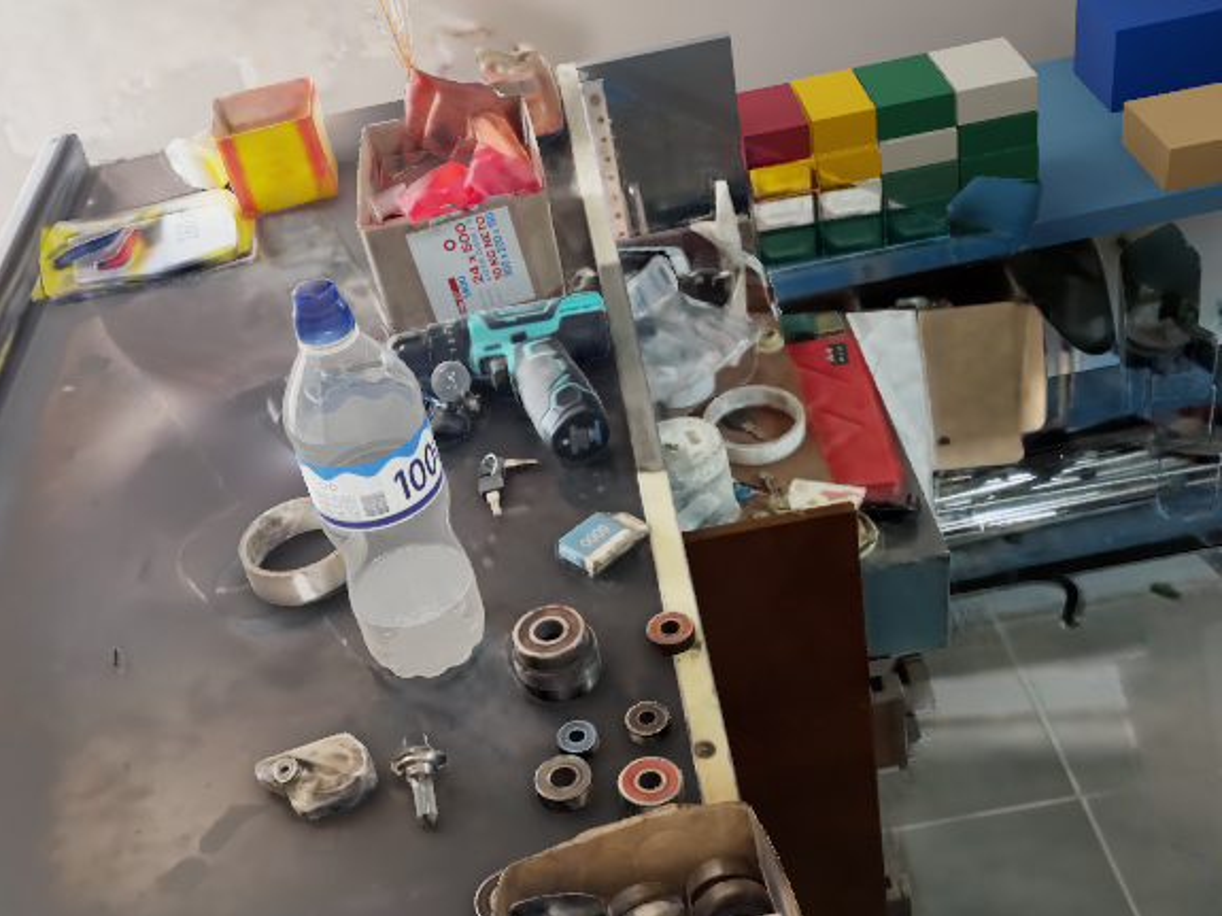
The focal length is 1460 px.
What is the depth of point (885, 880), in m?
1.425
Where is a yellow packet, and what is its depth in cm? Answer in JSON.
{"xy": [226, 239], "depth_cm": 148.1}
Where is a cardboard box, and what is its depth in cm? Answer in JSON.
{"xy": [434, 290], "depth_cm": 125.5}
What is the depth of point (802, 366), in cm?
145.2
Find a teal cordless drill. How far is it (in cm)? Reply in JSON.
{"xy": [502, 349], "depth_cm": 116.4}
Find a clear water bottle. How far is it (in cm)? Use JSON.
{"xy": [347, 451], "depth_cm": 82.4}
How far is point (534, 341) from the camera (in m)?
1.160
